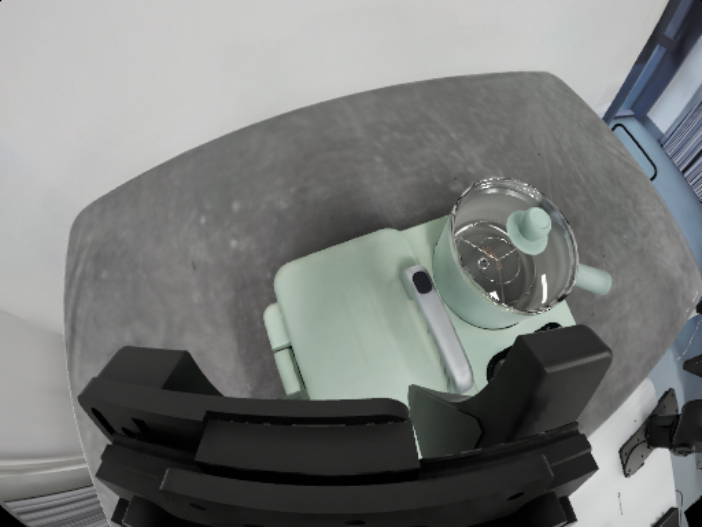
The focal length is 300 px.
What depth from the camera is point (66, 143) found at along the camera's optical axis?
0.357m

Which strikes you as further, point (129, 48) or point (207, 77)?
point (207, 77)

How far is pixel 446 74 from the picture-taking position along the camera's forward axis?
2.004ft

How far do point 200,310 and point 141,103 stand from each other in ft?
1.265

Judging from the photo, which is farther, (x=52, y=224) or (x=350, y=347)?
(x=52, y=224)

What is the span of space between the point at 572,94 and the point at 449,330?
34.08 inches

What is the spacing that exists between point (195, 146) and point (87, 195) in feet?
0.947

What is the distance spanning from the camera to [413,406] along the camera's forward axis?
13.5 cm

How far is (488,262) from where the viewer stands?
259mm

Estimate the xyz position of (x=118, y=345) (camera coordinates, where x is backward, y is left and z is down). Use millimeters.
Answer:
(-380, 382, 134)

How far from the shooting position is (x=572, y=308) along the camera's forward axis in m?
0.391

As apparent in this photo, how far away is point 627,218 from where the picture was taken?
1.494 feet

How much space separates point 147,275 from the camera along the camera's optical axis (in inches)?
16.77

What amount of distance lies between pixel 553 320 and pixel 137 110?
74.4 cm

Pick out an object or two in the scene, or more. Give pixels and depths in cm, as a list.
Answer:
- green pot (446, 279): 31.6 cm
- clear pot lid (523, 228): 25.0 cm

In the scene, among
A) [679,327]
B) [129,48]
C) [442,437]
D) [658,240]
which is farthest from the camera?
[658,240]

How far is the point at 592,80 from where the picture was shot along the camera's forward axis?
2.456ft

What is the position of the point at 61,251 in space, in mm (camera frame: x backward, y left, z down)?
(-556, 797, -32)
